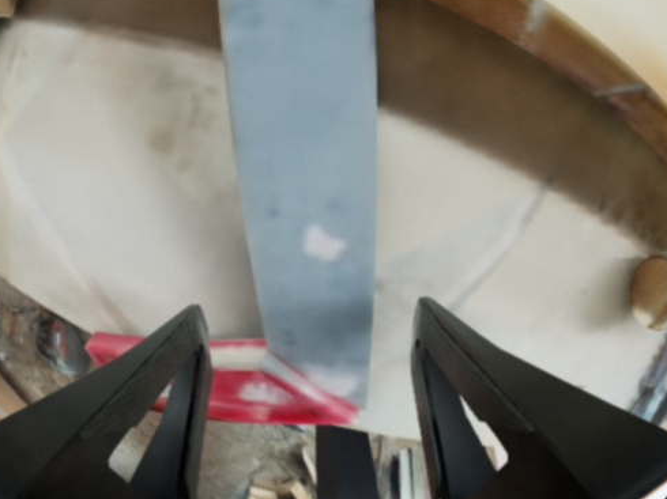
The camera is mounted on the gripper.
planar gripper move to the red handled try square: left by 0 cm / up by 3 cm
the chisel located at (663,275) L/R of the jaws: right
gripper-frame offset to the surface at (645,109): right by 12 cm / up by 7 cm / forward by 1 cm
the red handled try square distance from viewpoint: 10 cm
